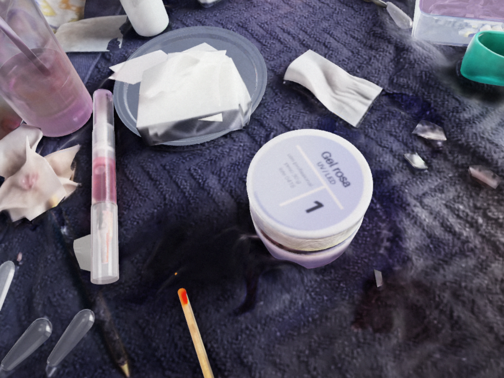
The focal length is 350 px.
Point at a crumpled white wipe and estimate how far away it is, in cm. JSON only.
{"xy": [347, 95], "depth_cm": 21.4}
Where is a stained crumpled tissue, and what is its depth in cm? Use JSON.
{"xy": [50, 176], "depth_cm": 18.8}
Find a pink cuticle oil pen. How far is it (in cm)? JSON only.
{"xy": [107, 163], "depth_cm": 19.5}
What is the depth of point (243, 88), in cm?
20.8
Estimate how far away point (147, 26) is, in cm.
24.8
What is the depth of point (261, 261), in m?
0.15
